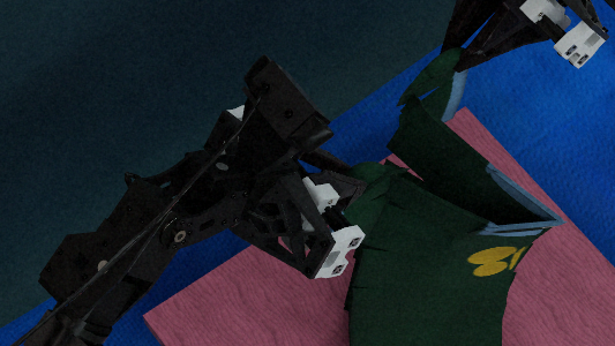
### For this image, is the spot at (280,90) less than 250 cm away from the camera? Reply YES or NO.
YES

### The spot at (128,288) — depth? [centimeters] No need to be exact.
Roughly 141 cm.

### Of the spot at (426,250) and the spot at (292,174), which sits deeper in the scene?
It would be the spot at (426,250).

